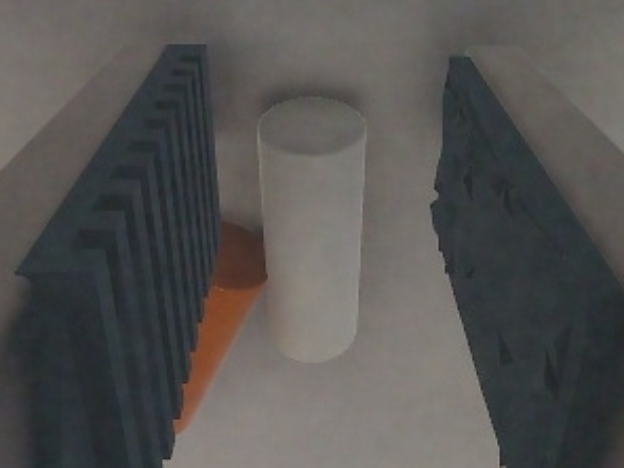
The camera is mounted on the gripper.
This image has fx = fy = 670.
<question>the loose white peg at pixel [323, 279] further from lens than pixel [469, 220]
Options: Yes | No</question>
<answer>Yes</answer>
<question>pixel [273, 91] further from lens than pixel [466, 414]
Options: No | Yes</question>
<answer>No</answer>
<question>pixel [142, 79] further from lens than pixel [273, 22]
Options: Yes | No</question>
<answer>No</answer>
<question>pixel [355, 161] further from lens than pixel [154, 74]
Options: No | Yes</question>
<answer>Yes</answer>
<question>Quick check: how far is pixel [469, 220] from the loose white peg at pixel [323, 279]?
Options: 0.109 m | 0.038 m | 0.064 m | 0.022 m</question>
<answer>0.038 m</answer>
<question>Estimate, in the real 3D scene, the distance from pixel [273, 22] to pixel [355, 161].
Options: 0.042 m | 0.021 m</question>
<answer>0.021 m</answer>
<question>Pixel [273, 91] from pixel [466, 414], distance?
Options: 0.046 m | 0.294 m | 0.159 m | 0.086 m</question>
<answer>0.086 m</answer>
